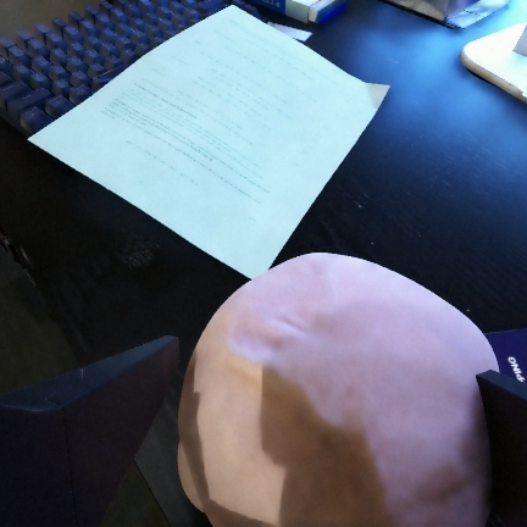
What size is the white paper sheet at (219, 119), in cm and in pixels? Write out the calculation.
True size ~ 22.5 cm
Opposite edges: (132, 64), (324, 185)
Apparent size = sqrt((324 - 132)**2 + (185 - 64)**2) = 227 px
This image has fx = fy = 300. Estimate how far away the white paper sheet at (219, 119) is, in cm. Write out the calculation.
Distance from the camera = focal length * true size / apparent size = 300 * 22.5 / 227 = 29.7 cm
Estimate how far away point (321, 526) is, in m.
0.066
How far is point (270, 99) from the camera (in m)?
0.307
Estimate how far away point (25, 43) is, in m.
0.297
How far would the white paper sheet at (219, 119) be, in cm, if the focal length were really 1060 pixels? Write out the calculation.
Distance from the camera = focal length * true size / apparent size = 1060 * 22.5 / 227 = 105.1 cm
